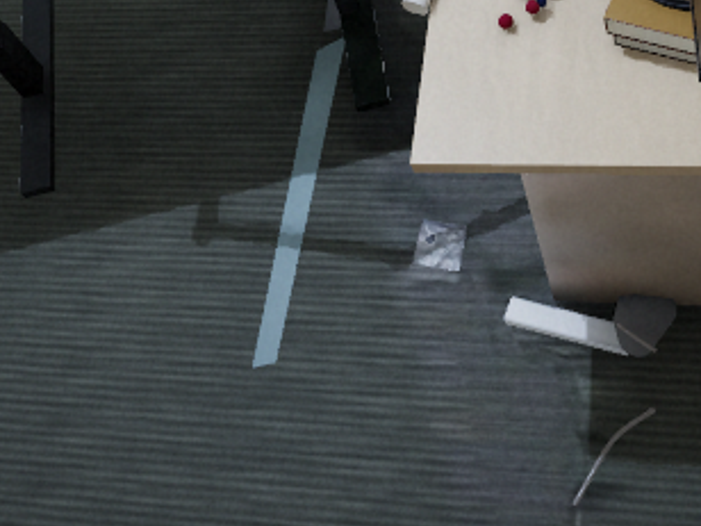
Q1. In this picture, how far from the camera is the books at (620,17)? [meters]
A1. 1.59

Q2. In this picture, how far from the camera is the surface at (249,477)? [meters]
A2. 2.35

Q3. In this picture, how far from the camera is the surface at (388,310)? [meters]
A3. 2.41

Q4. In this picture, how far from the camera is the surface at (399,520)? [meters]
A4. 2.23

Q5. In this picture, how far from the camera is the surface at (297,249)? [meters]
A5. 2.52

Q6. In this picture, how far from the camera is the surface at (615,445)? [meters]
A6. 2.18

